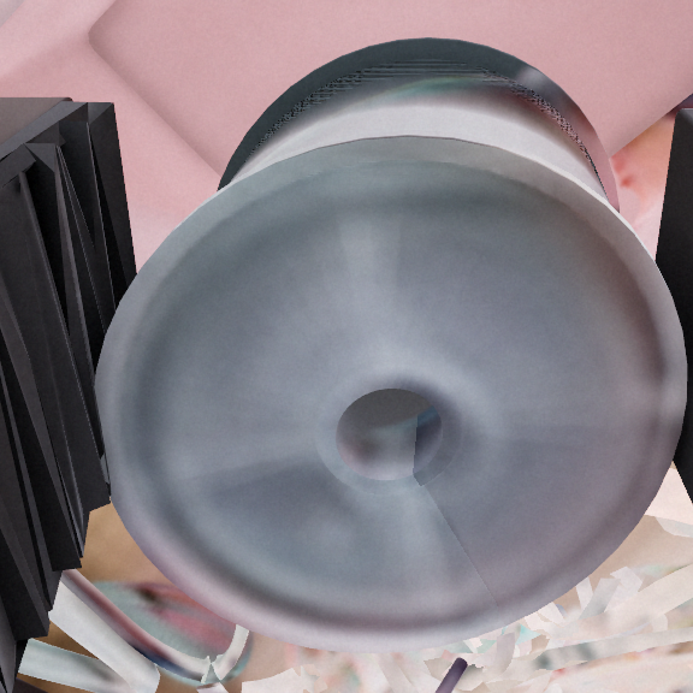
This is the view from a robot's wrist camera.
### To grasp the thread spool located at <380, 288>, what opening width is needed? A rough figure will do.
About 5cm across.

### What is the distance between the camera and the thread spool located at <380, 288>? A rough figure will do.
About 7cm from the camera.

